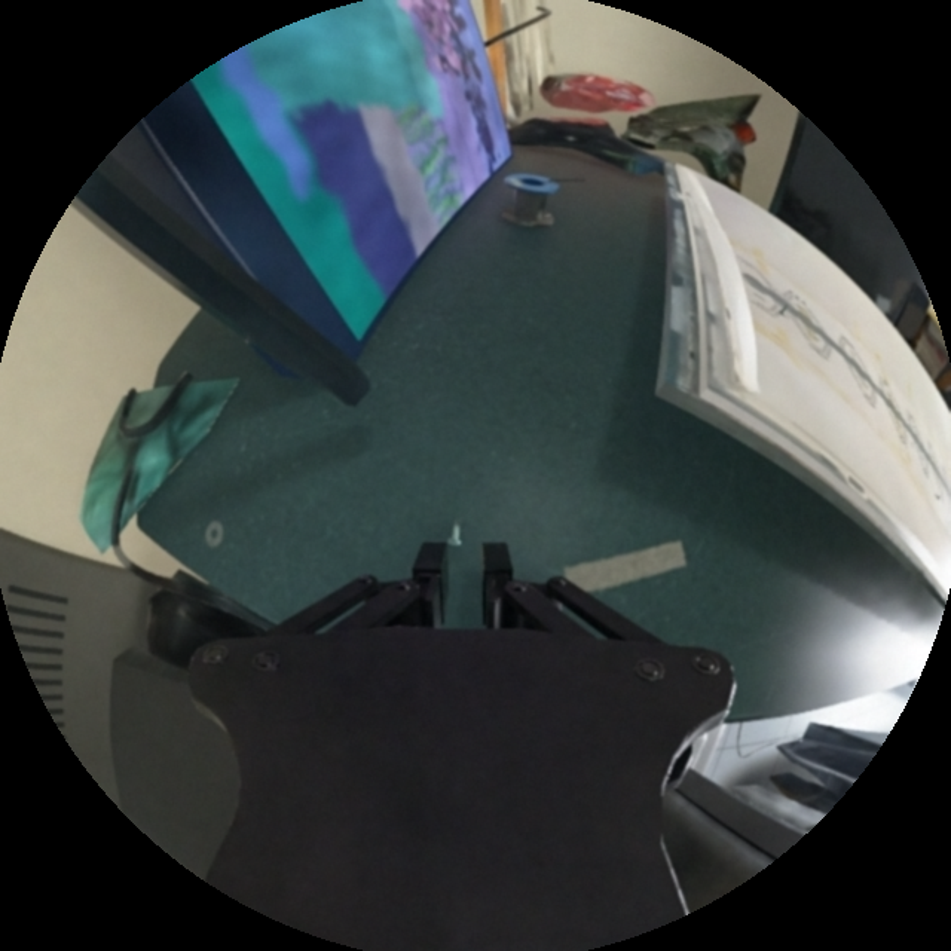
You point straight at the white panel @ 721,333 after moving 0.100 m to the right and 0.086 m up.
The approach-axis offset between the TCP and the white panel @ 721,333 is 0.007 m.
Judging by the wrist camera, the tool tip reaches alignment with the blue spool @ 534,207 by moving up.
Along the gripper's pointing direction, the blue spool @ 534,207 lies ahead of the fingertips by 0.141 m.
Only counting the approach direction, the spot at 400,219 is forward of the fingertip plane by 0.086 m.
Along the gripper's pointing direction, the spot at 379,106 lies ahead of the fingertips by 0.039 m.
The approach-axis offset between the TCP and the spot at 818,390 is 0.029 m.
